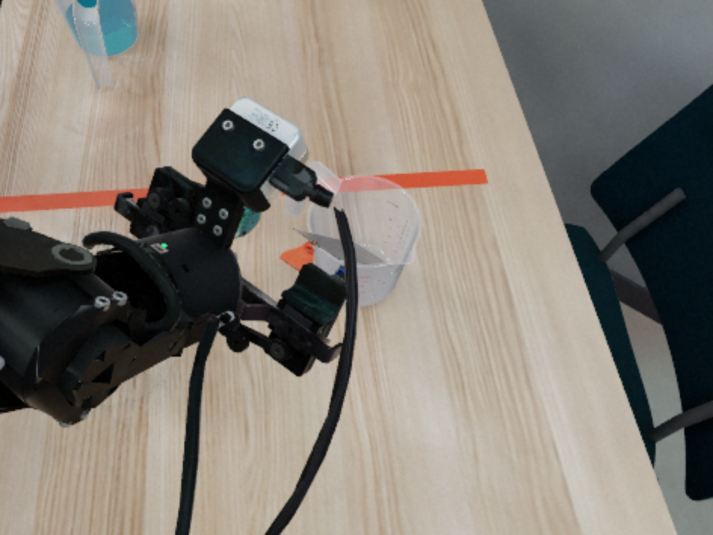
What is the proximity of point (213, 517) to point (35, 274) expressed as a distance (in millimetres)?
303

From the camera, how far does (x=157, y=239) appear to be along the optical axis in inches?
12.33

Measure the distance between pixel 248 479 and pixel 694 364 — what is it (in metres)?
0.586

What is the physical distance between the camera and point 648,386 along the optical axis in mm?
1387

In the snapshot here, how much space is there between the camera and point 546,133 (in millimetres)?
1313

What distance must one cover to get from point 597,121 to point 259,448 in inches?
38.67

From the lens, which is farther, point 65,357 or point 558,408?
point 558,408

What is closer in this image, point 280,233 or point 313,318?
point 313,318

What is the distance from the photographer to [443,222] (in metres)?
0.642

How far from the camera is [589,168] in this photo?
1.308 meters

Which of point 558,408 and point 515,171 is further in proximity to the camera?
point 515,171

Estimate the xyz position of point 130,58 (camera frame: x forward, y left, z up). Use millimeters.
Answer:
(744, 263, 243)

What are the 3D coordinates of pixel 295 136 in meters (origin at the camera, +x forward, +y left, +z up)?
(0.314, 0.030, 0.064)

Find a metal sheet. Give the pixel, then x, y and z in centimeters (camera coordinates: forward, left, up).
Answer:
(292, 257), at (42.0, 4.2, 0.6)

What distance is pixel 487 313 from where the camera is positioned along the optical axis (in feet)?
1.930

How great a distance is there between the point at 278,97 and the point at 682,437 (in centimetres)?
110.4

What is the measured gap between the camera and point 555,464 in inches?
20.31

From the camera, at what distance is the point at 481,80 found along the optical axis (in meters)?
0.758
